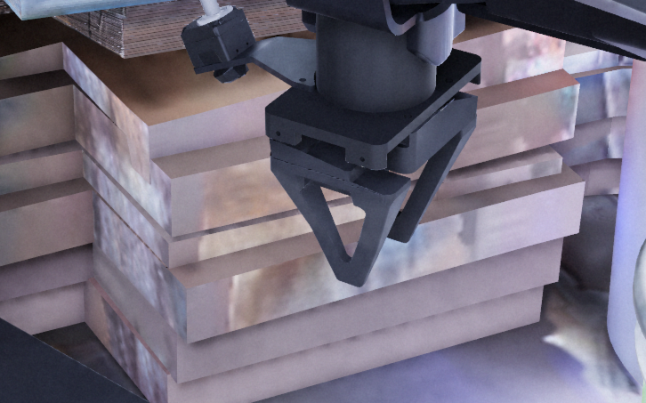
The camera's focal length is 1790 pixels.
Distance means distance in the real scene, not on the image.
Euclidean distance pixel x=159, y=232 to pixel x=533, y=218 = 0.263 m
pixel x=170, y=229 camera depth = 1.099 m
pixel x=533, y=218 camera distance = 1.207 m
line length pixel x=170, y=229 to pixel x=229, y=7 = 0.252 m
